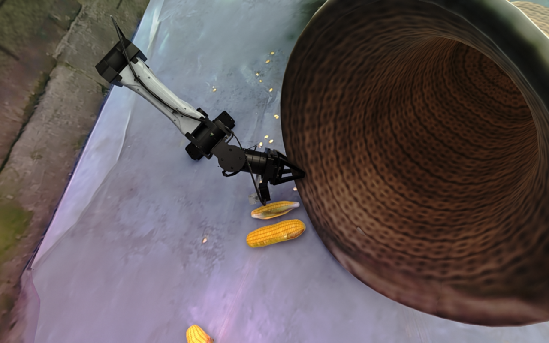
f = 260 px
> Hey, which is nearer the camera, the yellow corn ear at column 289, row 233 or the spot at pixel column 529, row 302?
The spot at pixel column 529, row 302.
> Hey, which is nearer the camera, the spot at pixel column 425, row 224 or the spot at pixel column 482, row 305?
The spot at pixel column 482, row 305.
> Hey, which is nearer the camera, the spot at pixel column 500, row 320 or the spot at pixel column 426, row 101?
The spot at pixel column 500, row 320.
> Camera distance of the spot at pixel column 454, row 128?
Around 638 millimeters.
> What's the distance from my viewpoint to the spot at pixel column 315, row 118?
Around 585 millimeters.
